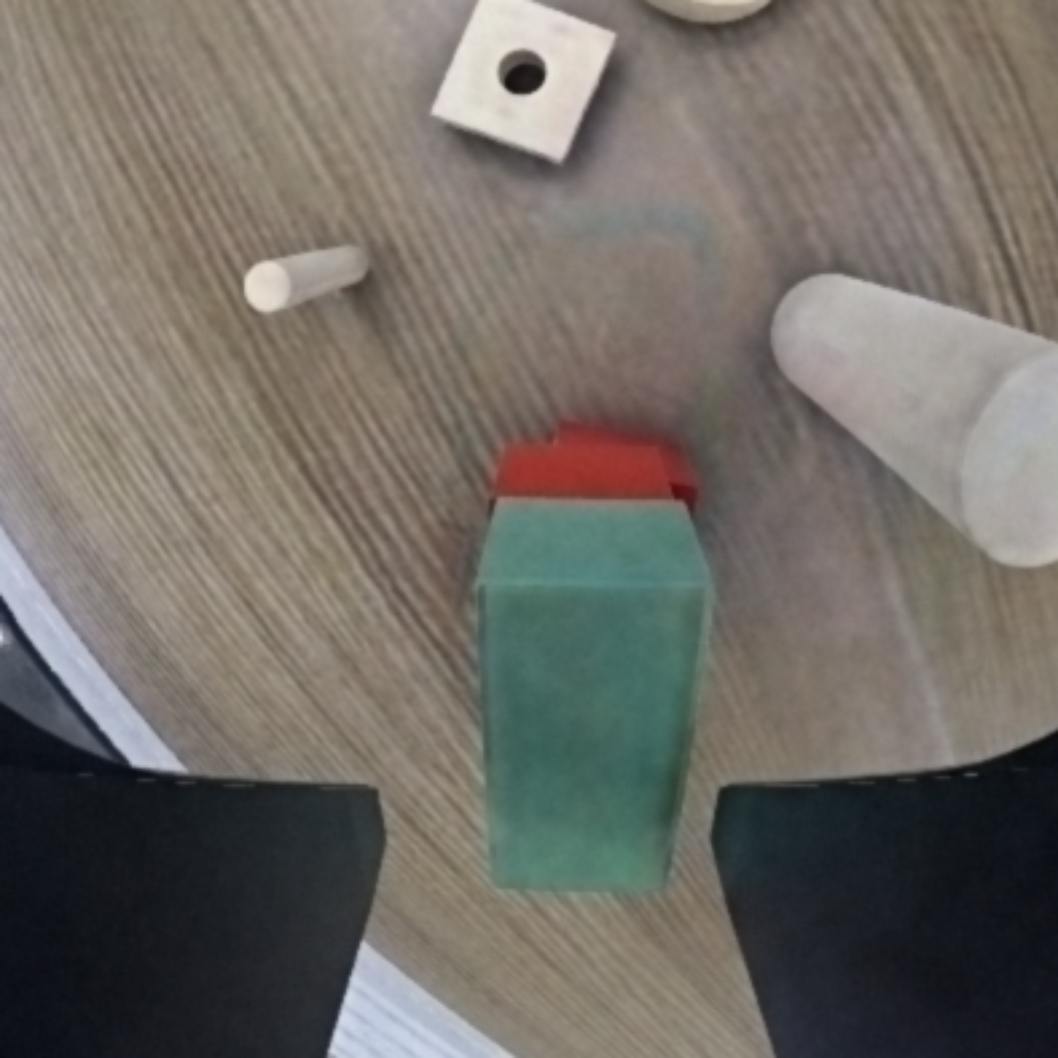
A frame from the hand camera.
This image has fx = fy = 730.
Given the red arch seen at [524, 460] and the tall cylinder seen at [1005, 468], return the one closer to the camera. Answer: tall cylinder
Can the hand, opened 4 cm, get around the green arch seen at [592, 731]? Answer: Yes.
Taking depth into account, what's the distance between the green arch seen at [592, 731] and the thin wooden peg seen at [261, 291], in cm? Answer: 8.7
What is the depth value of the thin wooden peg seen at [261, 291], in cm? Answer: 11.4
